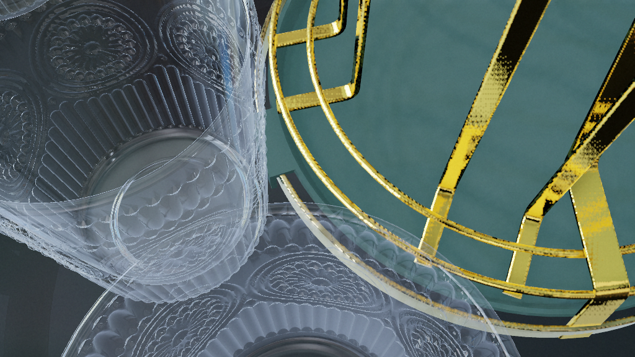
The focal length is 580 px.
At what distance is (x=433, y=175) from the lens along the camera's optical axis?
0.692 feet

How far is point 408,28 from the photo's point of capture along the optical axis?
0.240m

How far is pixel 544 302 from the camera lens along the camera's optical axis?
0.620ft

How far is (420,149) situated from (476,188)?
0.082ft

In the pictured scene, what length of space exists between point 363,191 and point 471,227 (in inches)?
1.57

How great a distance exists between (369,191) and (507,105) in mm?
66

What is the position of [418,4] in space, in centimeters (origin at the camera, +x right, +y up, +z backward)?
(4.3, 7.4, -24.6)

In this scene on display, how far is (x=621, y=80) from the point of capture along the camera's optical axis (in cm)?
14.7

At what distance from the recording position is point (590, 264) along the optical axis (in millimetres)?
164

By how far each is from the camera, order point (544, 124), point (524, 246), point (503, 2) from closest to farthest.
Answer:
point (524, 246)
point (544, 124)
point (503, 2)

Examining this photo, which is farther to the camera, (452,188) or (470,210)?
(470,210)

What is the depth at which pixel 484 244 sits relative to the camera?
20.0 centimetres

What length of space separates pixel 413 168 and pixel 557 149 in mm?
55

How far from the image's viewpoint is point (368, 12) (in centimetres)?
15.5

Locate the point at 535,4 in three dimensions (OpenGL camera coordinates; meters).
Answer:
(0.038, 0.031, -0.101)

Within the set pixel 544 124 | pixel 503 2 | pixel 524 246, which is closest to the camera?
pixel 524 246

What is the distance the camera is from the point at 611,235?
0.548ft

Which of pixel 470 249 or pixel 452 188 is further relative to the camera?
pixel 470 249

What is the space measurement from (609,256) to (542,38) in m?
0.110

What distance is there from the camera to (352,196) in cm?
20.7

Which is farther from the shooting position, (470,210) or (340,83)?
(340,83)

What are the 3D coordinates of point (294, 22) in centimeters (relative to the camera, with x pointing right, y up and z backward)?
(-1.0, 6.4, -23.8)

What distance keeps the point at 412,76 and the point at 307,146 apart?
52 millimetres
